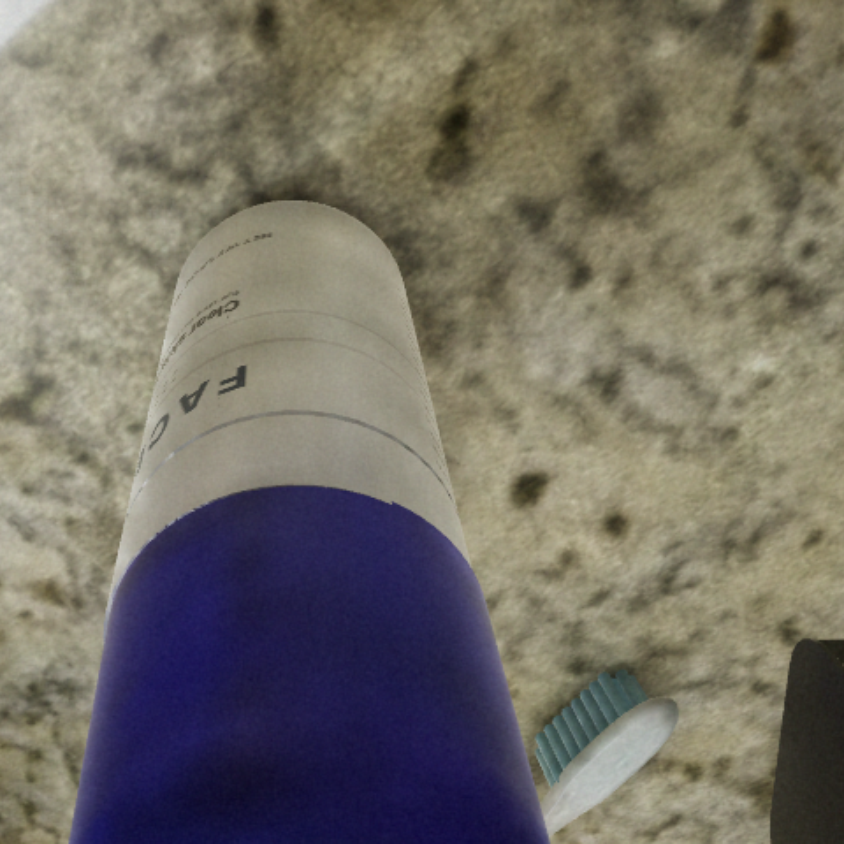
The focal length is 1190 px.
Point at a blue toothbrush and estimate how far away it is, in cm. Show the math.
Pixel: (607, 714)
Edges: (561, 712), (624, 782)
Span in pixels = √((624 − 561)² + (782 − 712)²) = 94 px
True span ≈ 1.7 cm
Distance from the camera = focal length × true span ÷ span in pixels = 1190 × 1.7 ÷ 94 = 21.5 cm
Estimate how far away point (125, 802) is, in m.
0.079
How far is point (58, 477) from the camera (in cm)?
20.1
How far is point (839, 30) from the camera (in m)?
0.168
